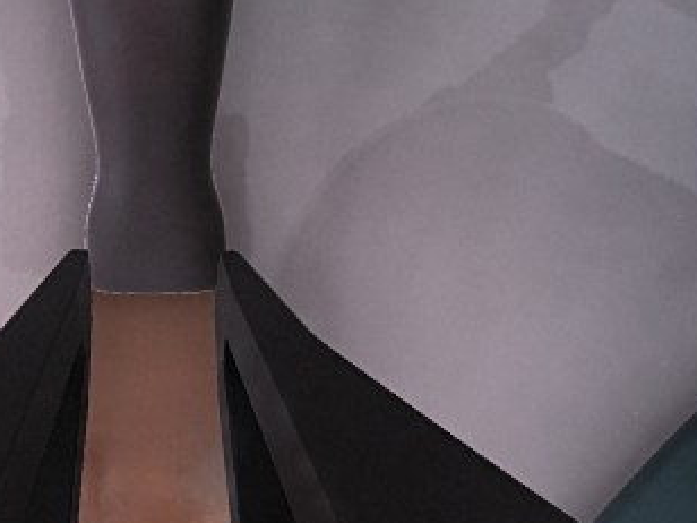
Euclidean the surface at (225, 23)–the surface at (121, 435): 0.099 m
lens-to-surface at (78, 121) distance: 0.134 m
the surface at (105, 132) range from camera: 0.115 m
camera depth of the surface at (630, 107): 0.178 m
